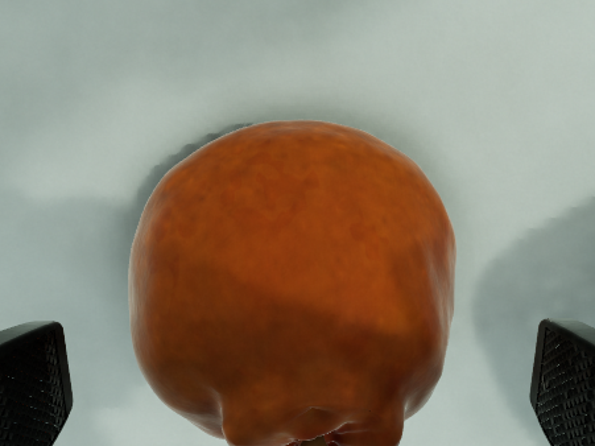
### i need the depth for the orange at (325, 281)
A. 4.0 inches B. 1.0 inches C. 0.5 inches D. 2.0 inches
A

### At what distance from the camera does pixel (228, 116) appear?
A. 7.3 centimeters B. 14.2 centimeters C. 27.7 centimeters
B

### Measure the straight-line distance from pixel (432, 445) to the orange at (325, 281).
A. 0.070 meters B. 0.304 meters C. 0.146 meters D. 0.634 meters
C

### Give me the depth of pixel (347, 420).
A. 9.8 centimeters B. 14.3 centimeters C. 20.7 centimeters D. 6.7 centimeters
A

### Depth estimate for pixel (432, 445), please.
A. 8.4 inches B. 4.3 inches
A

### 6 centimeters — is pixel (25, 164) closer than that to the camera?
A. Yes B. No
B

